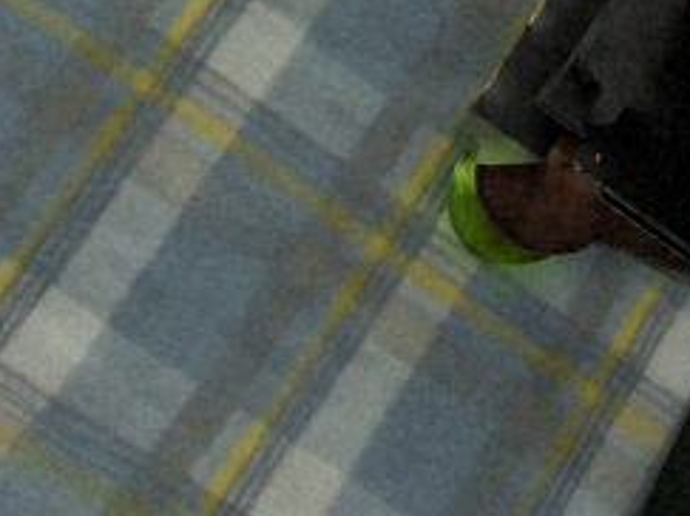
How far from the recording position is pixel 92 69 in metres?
0.304

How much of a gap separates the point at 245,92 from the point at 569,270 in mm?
123

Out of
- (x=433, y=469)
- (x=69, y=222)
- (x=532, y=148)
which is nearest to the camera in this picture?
(x=532, y=148)

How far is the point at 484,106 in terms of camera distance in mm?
230

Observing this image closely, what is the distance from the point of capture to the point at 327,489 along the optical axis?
311 millimetres

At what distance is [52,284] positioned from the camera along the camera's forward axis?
296mm

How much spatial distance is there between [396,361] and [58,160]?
0.400 ft

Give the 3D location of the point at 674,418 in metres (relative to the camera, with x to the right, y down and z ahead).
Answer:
(0.113, 0.055, 0.343)

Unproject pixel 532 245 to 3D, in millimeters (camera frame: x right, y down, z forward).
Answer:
(57, -4, 307)

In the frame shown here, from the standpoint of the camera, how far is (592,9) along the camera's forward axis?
230 millimetres

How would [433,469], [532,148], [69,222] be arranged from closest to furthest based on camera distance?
[532,148]
[69,222]
[433,469]

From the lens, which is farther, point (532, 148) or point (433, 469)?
point (433, 469)

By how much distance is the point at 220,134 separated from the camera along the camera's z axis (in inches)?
12.34

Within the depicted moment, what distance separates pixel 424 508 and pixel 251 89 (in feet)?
0.474

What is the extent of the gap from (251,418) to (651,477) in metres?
0.139

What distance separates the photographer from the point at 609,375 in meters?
0.338

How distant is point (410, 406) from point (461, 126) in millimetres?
93

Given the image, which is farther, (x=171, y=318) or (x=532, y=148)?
(x=171, y=318)

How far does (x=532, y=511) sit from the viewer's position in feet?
1.075

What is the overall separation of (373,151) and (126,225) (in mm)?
82

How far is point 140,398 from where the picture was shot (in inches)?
11.79

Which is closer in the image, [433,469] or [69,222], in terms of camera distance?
[69,222]

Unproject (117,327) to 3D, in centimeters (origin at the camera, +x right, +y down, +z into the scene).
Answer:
(-6.9, 2.1, 30.1)
